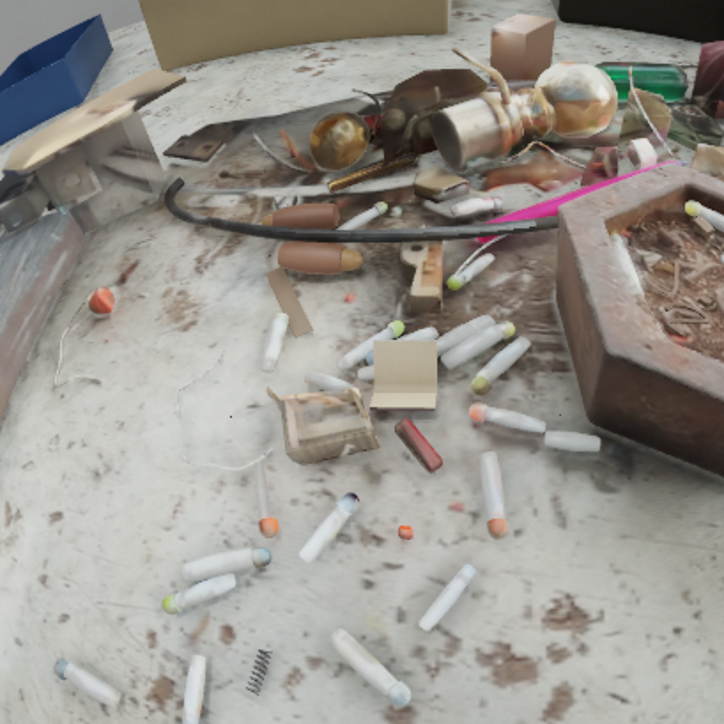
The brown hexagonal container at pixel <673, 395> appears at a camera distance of 12.3 centimeters.
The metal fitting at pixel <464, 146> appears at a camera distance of 22.3 centimeters.
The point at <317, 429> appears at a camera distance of 17.4 centimeters.
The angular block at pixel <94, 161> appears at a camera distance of 24.7 centimeters.
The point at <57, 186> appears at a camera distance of 23.8 centimeters.
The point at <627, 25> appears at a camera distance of 35.0 centimeters.
